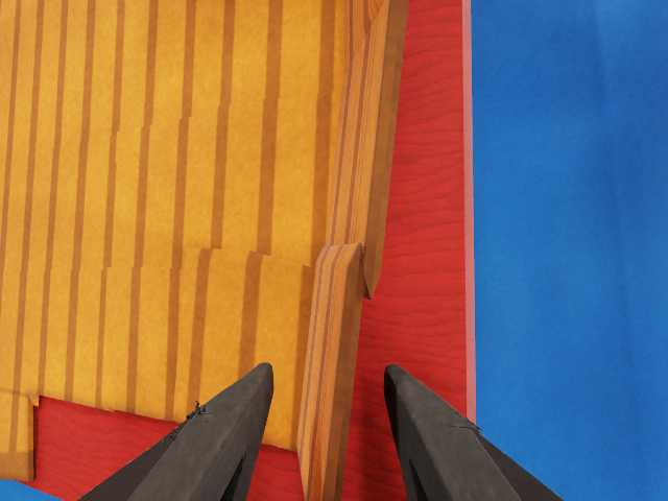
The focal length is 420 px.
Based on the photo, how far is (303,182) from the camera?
170mm

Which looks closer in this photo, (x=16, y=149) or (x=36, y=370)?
(x=36, y=370)

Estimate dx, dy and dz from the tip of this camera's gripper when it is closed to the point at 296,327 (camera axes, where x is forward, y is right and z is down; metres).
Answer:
(0.047, -0.013, -0.005)

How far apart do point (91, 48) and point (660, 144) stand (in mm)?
293

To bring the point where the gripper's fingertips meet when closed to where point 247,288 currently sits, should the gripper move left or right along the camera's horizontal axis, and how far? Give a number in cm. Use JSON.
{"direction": "left", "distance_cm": 3.5}

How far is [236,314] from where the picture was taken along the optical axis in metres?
0.18

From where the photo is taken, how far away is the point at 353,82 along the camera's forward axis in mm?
139

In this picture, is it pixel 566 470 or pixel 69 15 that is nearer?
pixel 566 470

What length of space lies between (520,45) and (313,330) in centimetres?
17.6

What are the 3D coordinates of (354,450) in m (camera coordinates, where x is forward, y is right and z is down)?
(0.158, 0.008, 0.075)

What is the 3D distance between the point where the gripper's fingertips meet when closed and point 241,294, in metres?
0.07

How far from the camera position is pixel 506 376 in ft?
0.67

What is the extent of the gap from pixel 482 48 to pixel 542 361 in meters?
0.16

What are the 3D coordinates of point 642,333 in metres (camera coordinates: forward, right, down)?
(0.180, 0.132, 0.035)

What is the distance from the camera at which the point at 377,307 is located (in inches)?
6.19

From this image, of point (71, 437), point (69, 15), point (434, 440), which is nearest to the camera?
point (434, 440)

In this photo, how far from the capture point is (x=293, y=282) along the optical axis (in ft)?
0.55

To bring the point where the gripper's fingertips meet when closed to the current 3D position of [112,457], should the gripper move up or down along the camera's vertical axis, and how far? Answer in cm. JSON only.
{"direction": "down", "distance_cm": 7.1}

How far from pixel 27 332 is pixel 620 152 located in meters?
0.33

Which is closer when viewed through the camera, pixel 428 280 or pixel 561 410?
pixel 428 280

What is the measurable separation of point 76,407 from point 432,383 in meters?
0.20

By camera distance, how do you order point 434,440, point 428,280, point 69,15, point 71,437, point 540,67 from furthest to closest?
point 69,15
point 71,437
point 540,67
point 428,280
point 434,440

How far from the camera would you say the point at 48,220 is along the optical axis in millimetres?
248

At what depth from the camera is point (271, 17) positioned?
7.21 inches

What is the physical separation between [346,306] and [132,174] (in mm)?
169

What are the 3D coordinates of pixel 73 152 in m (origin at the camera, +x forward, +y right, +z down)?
(0.241, -0.149, -0.056)

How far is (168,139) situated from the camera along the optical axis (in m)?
0.21
